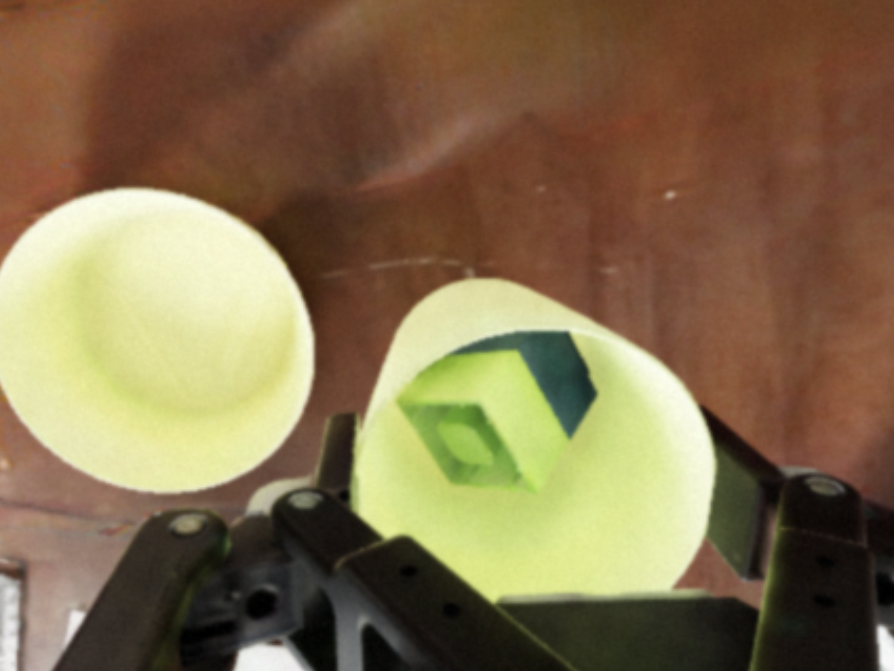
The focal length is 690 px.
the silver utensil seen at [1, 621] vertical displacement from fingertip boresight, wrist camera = Down: 169 mm.
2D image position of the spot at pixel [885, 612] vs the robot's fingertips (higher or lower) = Lower.
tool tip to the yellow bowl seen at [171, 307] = 180 mm.
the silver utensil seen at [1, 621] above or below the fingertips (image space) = Below.
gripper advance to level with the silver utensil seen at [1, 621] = 139 mm.
